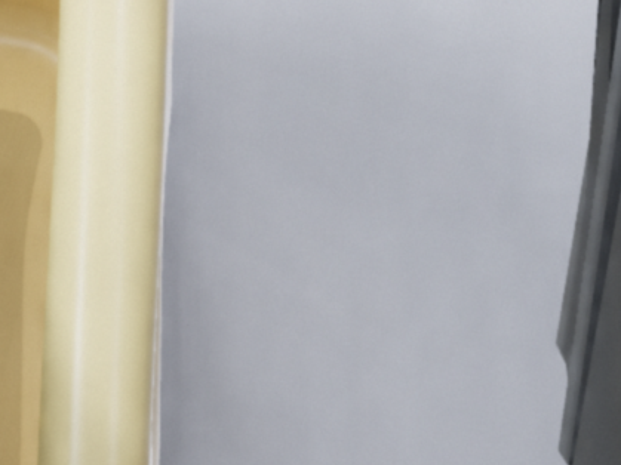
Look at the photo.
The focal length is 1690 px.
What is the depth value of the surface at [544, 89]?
192 millimeters
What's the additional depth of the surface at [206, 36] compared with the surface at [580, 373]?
116 millimeters
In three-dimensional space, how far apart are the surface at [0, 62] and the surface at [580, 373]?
118 millimeters
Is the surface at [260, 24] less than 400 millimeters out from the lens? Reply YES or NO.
YES
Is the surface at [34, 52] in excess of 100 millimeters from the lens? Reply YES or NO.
YES
